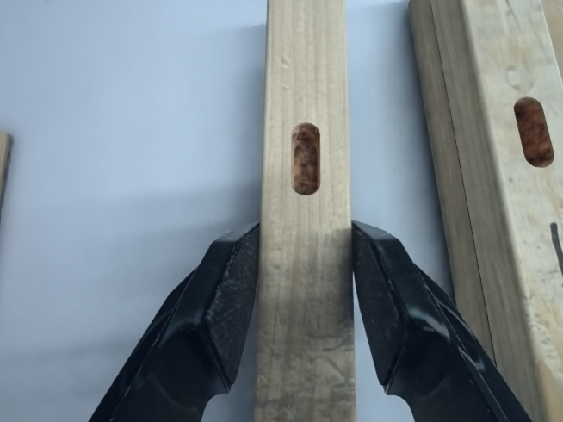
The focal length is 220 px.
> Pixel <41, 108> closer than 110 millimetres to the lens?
No.
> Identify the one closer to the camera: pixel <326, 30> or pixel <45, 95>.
Pixel <326, 30>.
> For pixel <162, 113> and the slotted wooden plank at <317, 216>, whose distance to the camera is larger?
Pixel <162, 113>.
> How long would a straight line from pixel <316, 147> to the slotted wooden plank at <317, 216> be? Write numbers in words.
Thirty-six millimetres.
